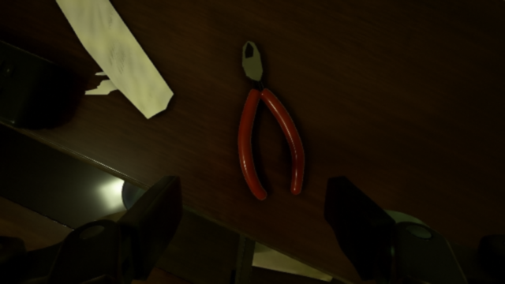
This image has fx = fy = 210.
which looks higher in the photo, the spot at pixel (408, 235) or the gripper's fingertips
the gripper's fingertips
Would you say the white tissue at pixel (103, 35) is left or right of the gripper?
left
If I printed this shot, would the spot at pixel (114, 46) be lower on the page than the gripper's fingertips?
nope
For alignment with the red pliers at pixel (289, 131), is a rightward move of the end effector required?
yep
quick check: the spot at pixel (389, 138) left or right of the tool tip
right
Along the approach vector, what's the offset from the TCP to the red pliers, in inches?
2.4 inches
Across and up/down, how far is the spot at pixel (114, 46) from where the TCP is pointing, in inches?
left: 4.3 inches, up: 3.3 inches
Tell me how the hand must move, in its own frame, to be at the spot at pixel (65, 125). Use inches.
left: 5.9 inches, up: 0.9 inches, forward: 2.7 inches
